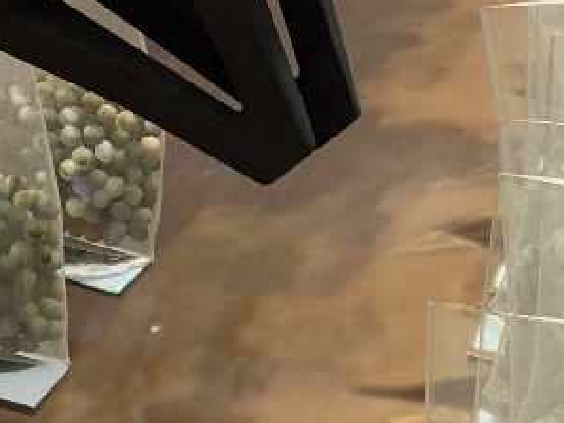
**The spot at pixel (187, 120) from the spot at pixel (302, 76), distance? Measure in millimeters.**
About 32 millimeters.

**Give the 3D distance separating the spot at pixel (99, 59) and the spot at pixel (107, 35). Measure in millimeters.**
About 9 millimeters.

**Where along the depth axis is the spot at pixel (251, 169), counting from the camera? Measure in millimeters.**
About 277 millimeters.

**I want to know how far the spot at pixel (183, 33) is from the spot at pixel (56, 4). Measure in millimeters.**
About 34 millimeters.

**From where this photo was taken, how far away is the spot at pixel (183, 33)? Measure in millimeters.**
About 305 millimeters.

**How far is the spot at pixel (107, 35) from me, looking through this camera? Measure in millimeters.**
About 280 millimeters.

**Find the distance between the spot at pixel (56, 4) and the camera. Measure in millimeters.**
About 281 millimeters.

